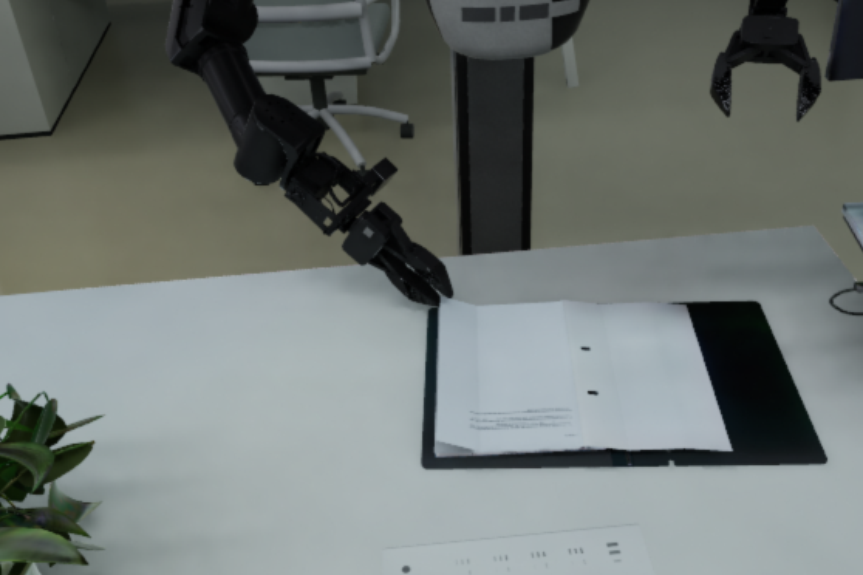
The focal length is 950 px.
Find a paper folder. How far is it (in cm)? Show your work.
Pixel: (515, 399)
Opposite edges: (425, 383), (794, 383)
Size in pixels = 794 - 425 = 369 px
Actual size: about 49.4 cm
Distance = focal length * actual size / size in pixels = 950 * 49.4 / 369 = 127.2 cm
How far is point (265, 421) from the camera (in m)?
1.27
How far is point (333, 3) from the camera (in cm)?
288.3
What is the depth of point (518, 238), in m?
1.96
